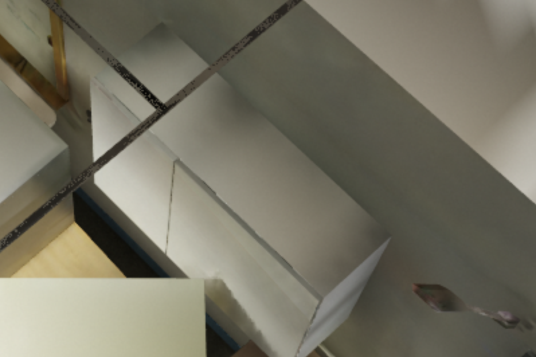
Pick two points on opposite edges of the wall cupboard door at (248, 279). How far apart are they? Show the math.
True size ≈ 61.2 cm
Edge pixels: (171, 202), (305, 336)
Size in the image = √((305 − 171)² + (336 − 202)²) = 190 px
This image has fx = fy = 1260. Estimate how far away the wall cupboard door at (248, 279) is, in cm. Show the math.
Depth = focal length × true size ÷ size in the image = 1260 × 61.2 ÷ 190 = 405.9 cm
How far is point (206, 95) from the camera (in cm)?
388.7
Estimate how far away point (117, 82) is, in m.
3.903
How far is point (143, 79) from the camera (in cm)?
390.6
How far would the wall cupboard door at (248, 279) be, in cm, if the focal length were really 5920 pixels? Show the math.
Depth = focal length × true size ÷ size in the image = 5920 × 61.2 ÷ 190 = 1906.9 cm
